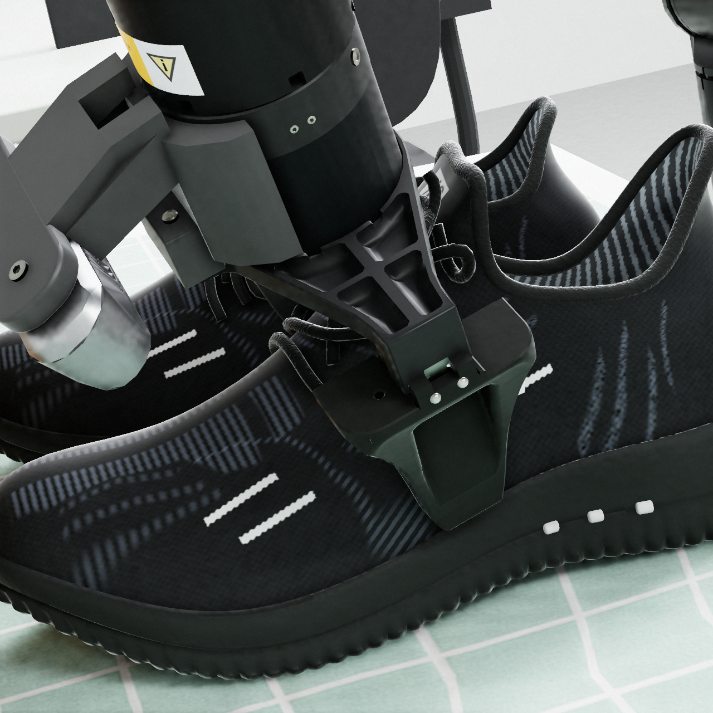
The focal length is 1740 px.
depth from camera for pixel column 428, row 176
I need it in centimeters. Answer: Around 50 cm.
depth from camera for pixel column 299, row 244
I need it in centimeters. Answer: Around 44 cm.
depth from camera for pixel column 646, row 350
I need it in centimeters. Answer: Around 52 cm.
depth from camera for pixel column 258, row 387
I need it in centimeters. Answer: Around 52 cm.
